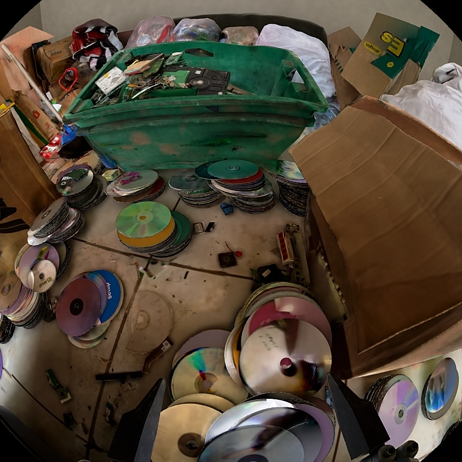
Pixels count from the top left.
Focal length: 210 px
point (368, 308) separation from fingertips:
10.0 centimetres
point (315, 251) separation from fingertips:
31.2 centimetres
point (396, 233) separation from fingertips:
15.9 centimetres
